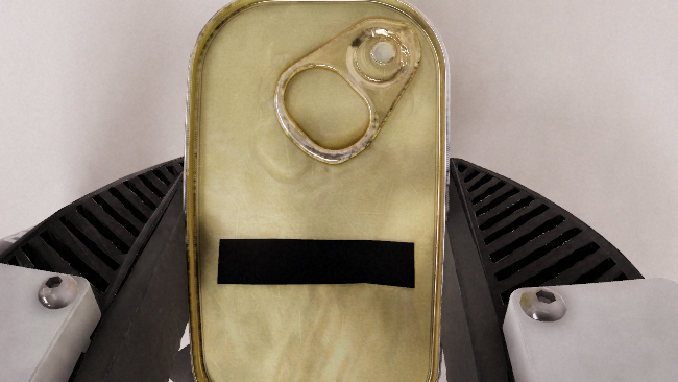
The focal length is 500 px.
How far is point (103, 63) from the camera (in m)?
0.224
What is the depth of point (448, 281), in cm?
9.4
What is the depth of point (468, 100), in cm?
21.7
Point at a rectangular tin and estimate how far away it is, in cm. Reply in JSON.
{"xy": [290, 240], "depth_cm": 10.4}
